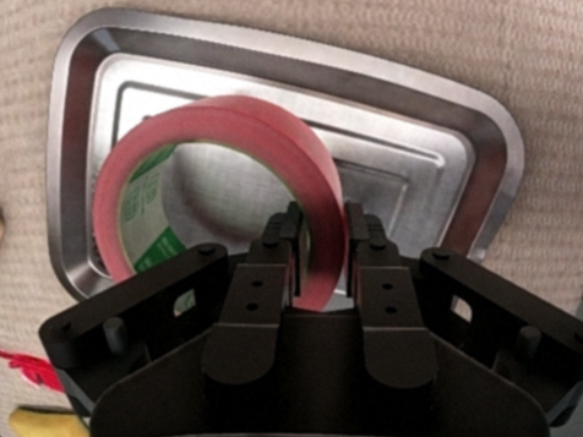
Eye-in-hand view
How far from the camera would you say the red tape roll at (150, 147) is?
134 mm
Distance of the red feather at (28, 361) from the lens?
288 mm
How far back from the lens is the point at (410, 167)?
197 mm
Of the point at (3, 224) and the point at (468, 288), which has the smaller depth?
the point at (468, 288)
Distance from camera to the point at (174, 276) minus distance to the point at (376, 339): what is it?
36 mm
